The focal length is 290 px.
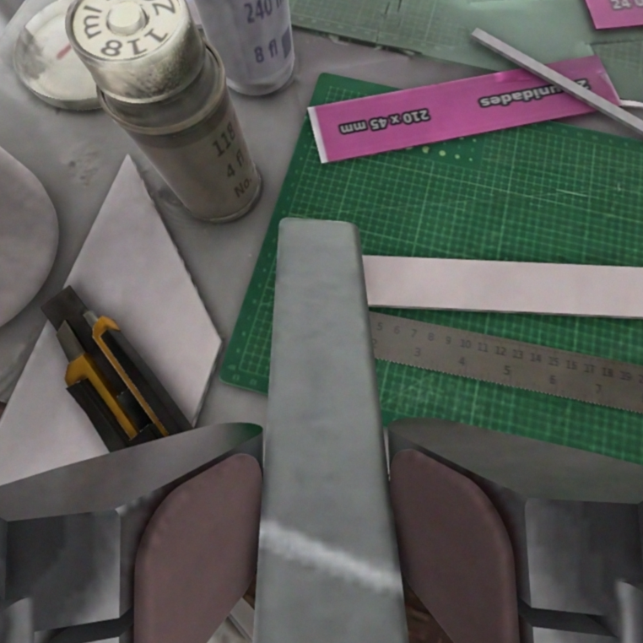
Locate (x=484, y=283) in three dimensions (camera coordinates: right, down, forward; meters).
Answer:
(0.096, -0.022, 0.170)

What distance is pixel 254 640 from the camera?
2.33 inches

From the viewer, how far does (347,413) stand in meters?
0.08

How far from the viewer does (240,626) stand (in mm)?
162

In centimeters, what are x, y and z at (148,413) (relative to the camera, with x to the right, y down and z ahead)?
(-8.6, 4.6, 15.1)

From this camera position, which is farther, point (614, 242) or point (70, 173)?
point (70, 173)

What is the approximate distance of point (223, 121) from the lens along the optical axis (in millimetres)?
137

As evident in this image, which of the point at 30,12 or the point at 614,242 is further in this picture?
the point at 30,12

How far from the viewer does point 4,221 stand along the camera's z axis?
15.5cm

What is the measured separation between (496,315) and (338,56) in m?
0.22

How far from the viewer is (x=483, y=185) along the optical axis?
190 millimetres

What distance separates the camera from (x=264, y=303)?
177 millimetres

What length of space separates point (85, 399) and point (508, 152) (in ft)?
0.95

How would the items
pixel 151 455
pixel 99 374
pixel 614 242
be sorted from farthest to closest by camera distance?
pixel 614 242 → pixel 99 374 → pixel 151 455

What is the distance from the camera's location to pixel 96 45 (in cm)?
10.6

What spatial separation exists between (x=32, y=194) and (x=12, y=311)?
69 mm

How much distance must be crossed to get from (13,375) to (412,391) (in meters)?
0.23
